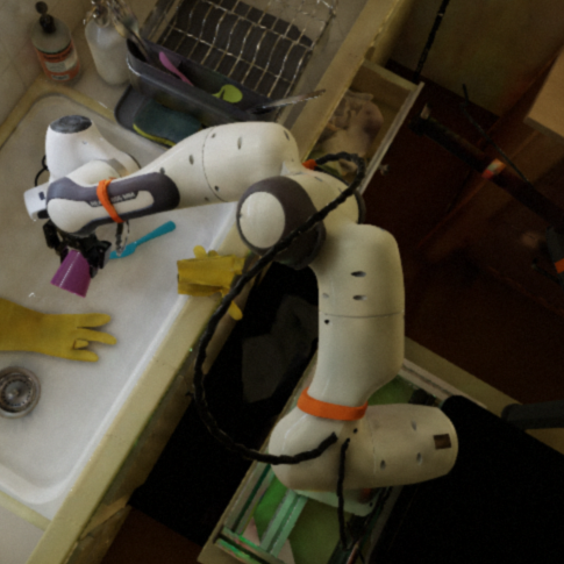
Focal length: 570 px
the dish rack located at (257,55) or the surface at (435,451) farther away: the dish rack located at (257,55)
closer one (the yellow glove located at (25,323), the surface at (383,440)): the surface at (383,440)
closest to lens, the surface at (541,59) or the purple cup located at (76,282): the purple cup located at (76,282)
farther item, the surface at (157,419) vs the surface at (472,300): the surface at (472,300)
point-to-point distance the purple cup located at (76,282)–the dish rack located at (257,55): 0.605 m
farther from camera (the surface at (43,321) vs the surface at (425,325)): the surface at (425,325)
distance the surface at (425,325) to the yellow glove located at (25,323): 1.414 m
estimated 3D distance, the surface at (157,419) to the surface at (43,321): 0.327 m
